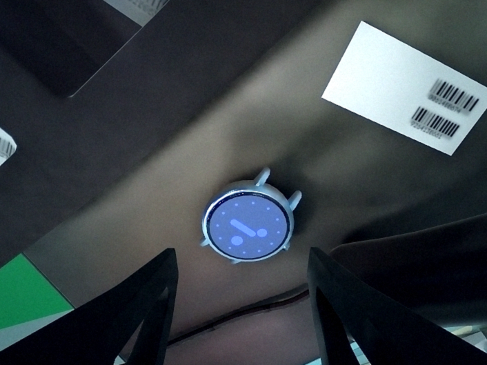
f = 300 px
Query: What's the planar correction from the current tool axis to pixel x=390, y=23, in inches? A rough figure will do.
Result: right 2 inches, up 3 inches
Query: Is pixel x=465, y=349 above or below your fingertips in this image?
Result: below
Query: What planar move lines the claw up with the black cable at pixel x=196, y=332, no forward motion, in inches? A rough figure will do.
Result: left 1 inch, down 3 inches
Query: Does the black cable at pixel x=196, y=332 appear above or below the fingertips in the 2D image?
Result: below
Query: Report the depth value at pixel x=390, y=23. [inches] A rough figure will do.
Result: 4 inches
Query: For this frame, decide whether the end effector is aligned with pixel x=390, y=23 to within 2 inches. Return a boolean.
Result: false
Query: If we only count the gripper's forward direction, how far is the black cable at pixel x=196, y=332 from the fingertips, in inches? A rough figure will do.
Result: 1 inch
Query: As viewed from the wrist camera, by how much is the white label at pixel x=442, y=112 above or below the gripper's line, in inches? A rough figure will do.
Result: up 2 inches
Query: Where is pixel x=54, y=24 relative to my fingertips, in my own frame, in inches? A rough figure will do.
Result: left 2 inches, up 3 inches, forward 1 inch
